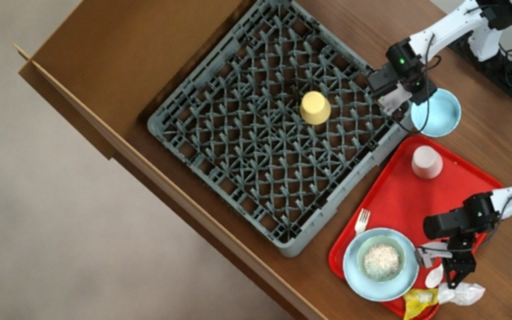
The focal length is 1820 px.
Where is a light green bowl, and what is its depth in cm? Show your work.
Pixel: (391, 241)
Endpoints: (364, 276), (398, 242)
Apparent size = √((398 − 364)² + (276 − 242)²) = 48 px
Physical size ≈ 11.8 cm
Depth = focal length × physical size ÷ apparent size = 1820 × 11.8 ÷ 48 = 447.4 cm
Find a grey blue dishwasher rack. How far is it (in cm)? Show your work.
Pixel: (157, 117)
Endpoints: (216, 194), (349, 48)
Apparent size = √((349 − 216)² + (194 − 48)²) = 197 px
Physical size ≈ 50.1 cm
Depth = focal length × physical size ÷ apparent size = 1820 × 50.1 ÷ 197 = 462.9 cm
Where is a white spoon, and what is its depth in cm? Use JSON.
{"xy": [434, 274], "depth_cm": 446.0}
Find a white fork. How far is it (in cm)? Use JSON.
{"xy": [359, 225], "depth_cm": 452.0}
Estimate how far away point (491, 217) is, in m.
4.069
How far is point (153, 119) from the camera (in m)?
4.578
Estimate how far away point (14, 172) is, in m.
5.528
